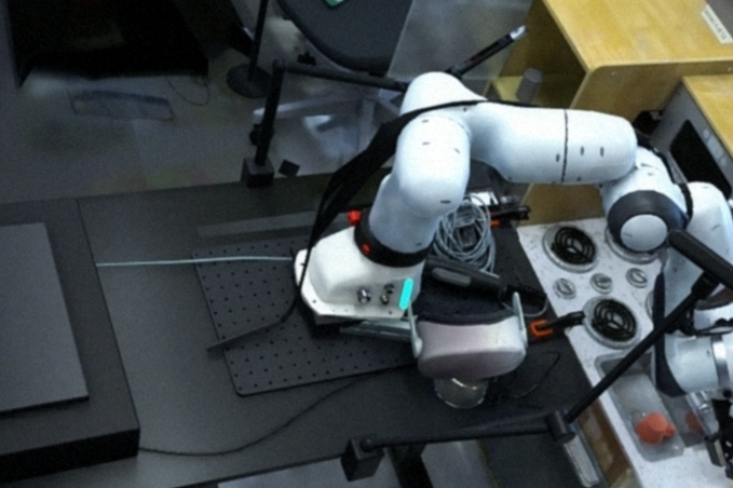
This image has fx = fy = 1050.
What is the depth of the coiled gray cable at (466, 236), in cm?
205.3
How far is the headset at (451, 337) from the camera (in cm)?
176.8
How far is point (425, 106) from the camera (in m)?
1.553
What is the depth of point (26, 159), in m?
2.724
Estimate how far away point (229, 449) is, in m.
1.640
